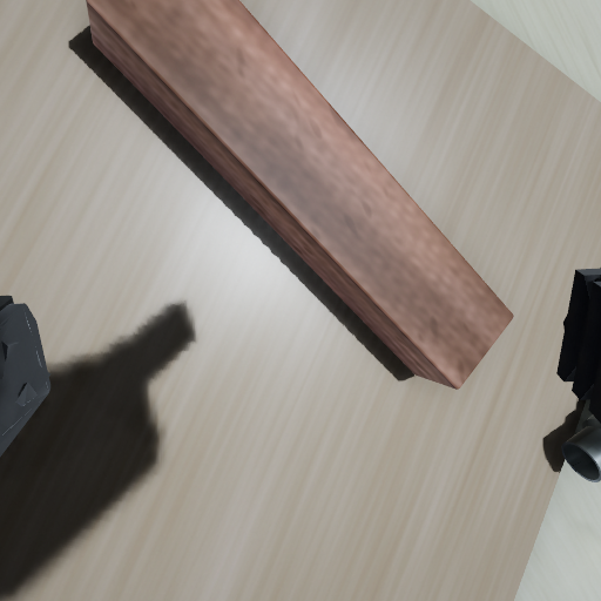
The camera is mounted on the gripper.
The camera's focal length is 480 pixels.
The scene depth at the spot at <346, 52> is 205mm.
The estimated distance from the spot at <522, 160> to the spot at <22, 17> is 223mm.
The spot at <22, 17> sits 163mm from the camera.
Seen from the camera, the spot at <522, 160> lies at a depth of 238mm.
The 3D distance between the spot at <346, 52> and the spot at <505, 40> comes to 85mm.
Checking the spot at <71, 60> against the spot at <533, 390>, the one with less depth is the spot at <71, 60>.
From the spot at <378, 193> to the spot at <71, 60> it is 123mm.
